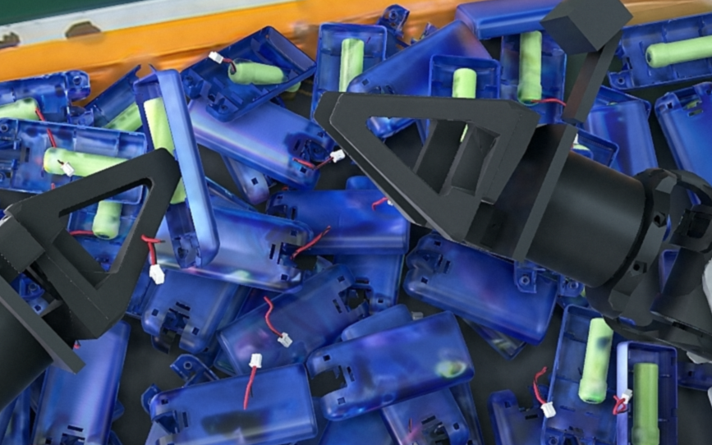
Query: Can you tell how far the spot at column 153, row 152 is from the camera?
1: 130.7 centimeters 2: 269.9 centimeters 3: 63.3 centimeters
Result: 3: 63.3 centimeters
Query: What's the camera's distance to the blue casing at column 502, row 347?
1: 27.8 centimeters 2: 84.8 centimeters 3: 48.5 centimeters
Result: 2: 84.8 centimeters
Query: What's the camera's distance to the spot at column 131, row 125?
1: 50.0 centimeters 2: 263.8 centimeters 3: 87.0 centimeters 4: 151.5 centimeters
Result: 3: 87.0 centimeters
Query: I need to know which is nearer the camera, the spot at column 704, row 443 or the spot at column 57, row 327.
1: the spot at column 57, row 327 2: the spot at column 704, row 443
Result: 1: the spot at column 57, row 327
